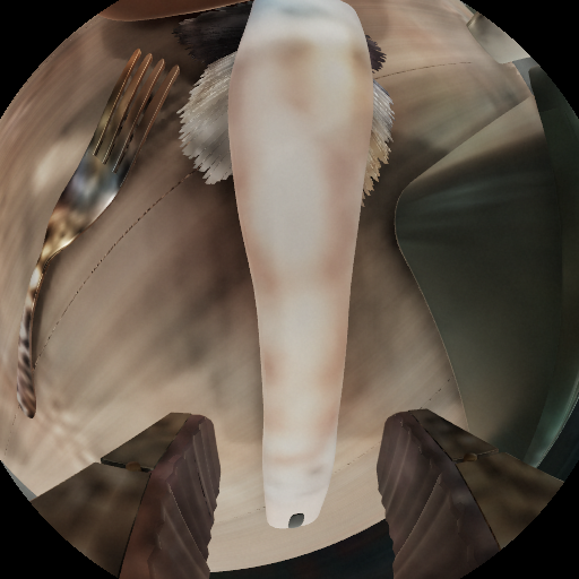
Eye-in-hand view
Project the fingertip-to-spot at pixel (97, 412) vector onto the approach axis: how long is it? 7 millimeters forward.
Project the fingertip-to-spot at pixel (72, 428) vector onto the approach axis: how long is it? 6 millimeters forward.
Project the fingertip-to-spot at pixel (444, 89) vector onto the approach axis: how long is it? 5 millimeters forward.
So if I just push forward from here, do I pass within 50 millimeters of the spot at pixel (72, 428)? No.
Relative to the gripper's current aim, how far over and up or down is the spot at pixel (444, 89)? Just 84 millimeters to the right and 166 millimeters up.
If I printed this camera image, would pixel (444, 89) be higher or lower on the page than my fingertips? In the camera image, pixel (444, 89) appears higher than the fingertips.
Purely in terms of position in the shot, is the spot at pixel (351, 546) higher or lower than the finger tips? The spot at pixel (351, 546) is lower in the shot.
